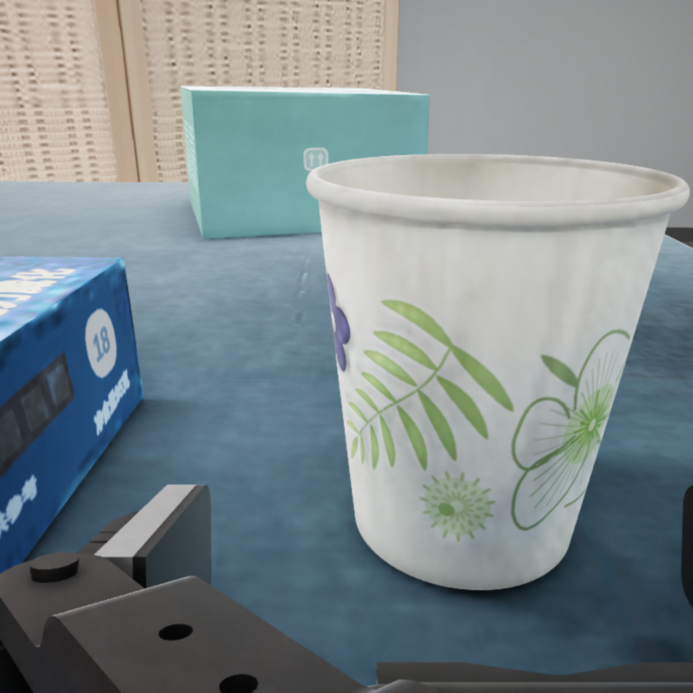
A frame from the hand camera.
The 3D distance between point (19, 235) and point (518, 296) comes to 0.440 m.
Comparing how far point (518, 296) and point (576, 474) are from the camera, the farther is point (576, 474).
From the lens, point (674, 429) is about 0.198 m away.
